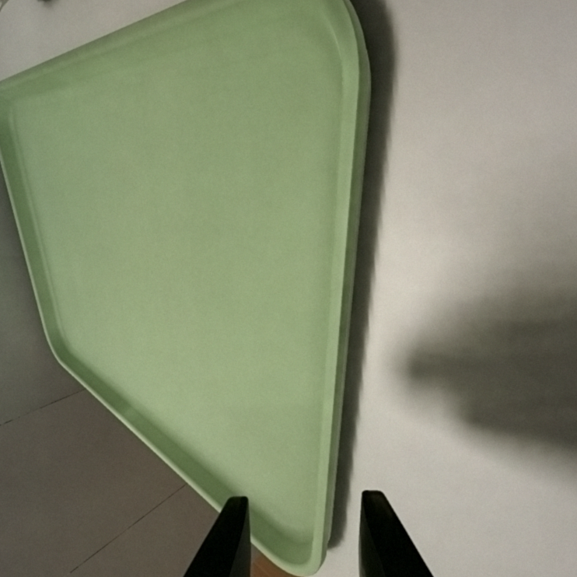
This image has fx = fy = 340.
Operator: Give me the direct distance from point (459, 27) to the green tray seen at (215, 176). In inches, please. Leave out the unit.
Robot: 4.2
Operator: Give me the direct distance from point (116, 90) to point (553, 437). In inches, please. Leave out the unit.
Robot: 9.9
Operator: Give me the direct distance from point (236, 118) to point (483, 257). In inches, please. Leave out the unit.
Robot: 4.3
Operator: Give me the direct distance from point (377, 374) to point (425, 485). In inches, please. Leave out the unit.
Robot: 1.8
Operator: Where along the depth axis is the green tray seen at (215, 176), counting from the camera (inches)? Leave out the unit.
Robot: 6.3
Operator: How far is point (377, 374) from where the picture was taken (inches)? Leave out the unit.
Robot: 5.1
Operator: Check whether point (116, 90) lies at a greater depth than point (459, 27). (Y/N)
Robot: Y.
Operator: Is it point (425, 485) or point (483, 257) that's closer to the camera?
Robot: point (483, 257)
